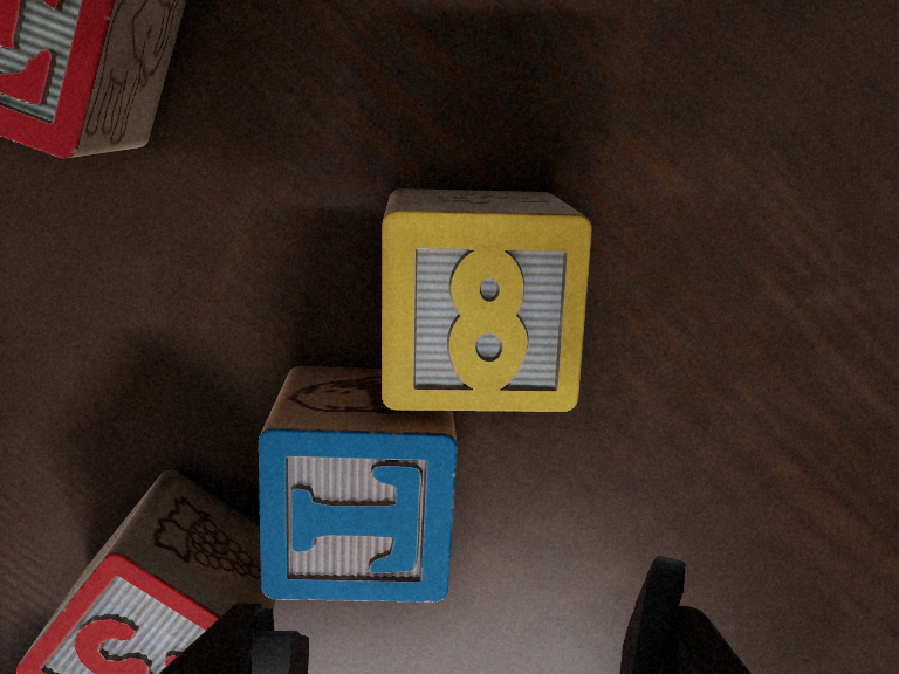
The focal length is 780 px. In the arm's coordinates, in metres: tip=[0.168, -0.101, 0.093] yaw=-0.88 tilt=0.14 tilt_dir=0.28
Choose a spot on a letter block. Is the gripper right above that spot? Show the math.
Letter block: at (344, 493)
Spot straight below the gripper: (445, 524)
Offset right in the picture ~ -0.015 m
Offset up in the picture ~ 0.005 m
Picture right, in the arm's axes = (cos(yaw), sin(yaw)) = (cos(-0.88), sin(-0.88)) = (0.637, -0.771)
Picture up, in the arm's axes = (-sin(yaw), cos(yaw)) = (0.771, 0.637)
Move = offset right * picture right + offset up * picture up = -0.015 * (0.637, -0.771) + 0.005 * (0.771, 0.637) = (-0.006, 0.015) m
Target = tip + move = (0.168, -0.101) + (-0.006, 0.015) = (0.162, -0.086) m
Distance to move = sqrt((-0.006)**2 + 0.015**2) = 0.016 m
Lined up (within 0.02 m)? 0.016 < 0.02, so yes
